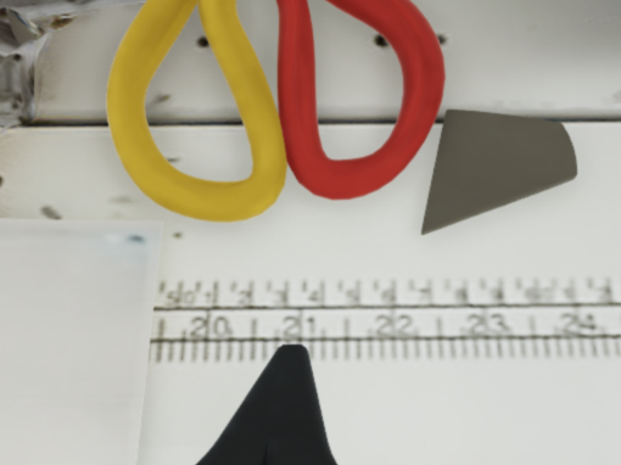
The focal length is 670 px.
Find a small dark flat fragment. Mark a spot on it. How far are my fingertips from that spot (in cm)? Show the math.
Where the fingertips would meet: at (294, 368), depth ≈ 12.3 cm
Small dark flat fragment: at (531, 155), depth ≈ 20.0 cm
Forward = object depth - fingertip depth = 20.0 - 12.3 = 7.7 cm
Right of the fingertips ≈ 6.3 cm
Down from the fingertips ≈ -5.1 cm
Total distance = √(forward² + right² + down²) = √(7.7² + 6.3² + (-5.1)²) = 11.2 cm
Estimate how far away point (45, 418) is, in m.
0.17
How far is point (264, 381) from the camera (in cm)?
10.5
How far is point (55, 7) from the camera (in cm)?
22.2
